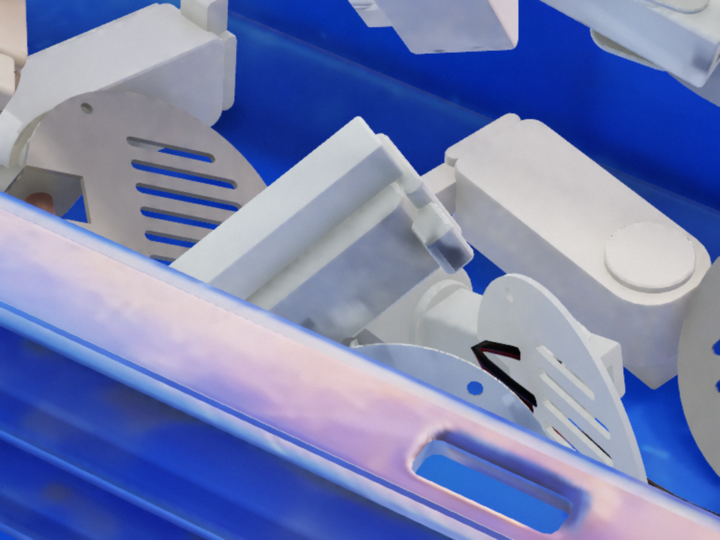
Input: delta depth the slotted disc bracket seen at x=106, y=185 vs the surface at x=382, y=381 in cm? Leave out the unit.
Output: 29.0
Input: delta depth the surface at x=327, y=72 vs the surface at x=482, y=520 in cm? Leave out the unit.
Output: 37.8
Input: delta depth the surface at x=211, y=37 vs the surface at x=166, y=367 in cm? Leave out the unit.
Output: 32.9
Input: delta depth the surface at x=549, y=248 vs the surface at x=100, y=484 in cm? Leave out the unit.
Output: 25.6
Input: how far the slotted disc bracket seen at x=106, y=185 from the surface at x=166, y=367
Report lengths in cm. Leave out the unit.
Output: 29.3
